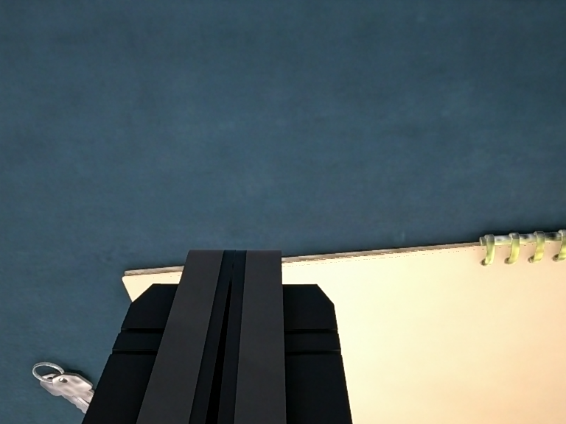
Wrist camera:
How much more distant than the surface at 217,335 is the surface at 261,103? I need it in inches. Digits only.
5.4
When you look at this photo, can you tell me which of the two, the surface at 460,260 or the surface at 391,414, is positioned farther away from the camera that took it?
surface at 391,414
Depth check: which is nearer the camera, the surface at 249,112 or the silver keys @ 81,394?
surface at 249,112
